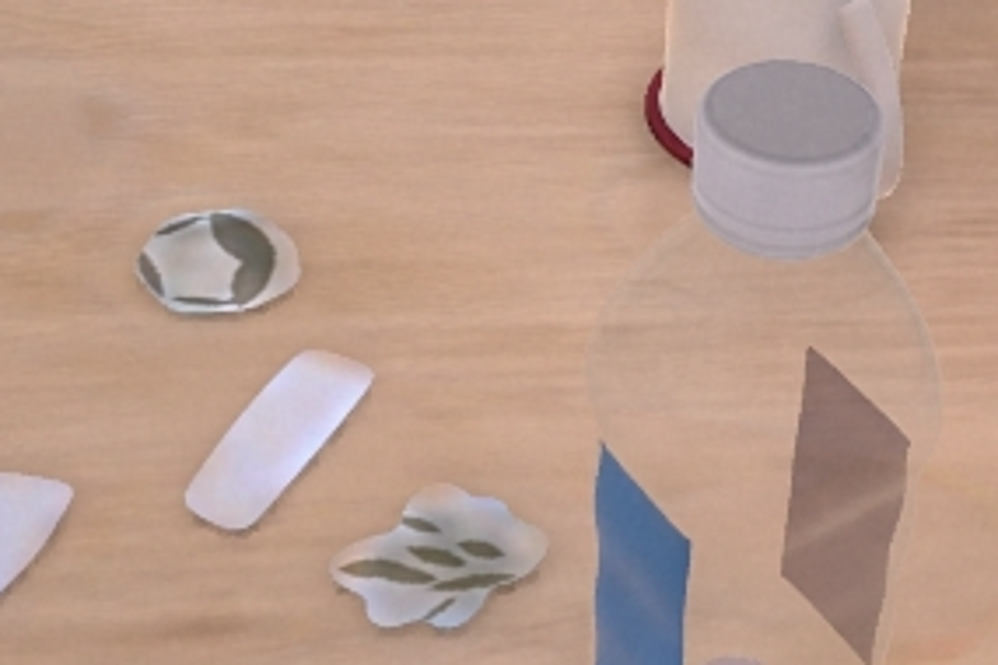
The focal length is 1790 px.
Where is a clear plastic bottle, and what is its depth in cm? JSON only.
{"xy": [730, 404], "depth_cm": 31.2}
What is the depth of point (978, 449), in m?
0.547
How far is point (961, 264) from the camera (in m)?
0.611
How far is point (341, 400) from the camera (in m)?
0.538
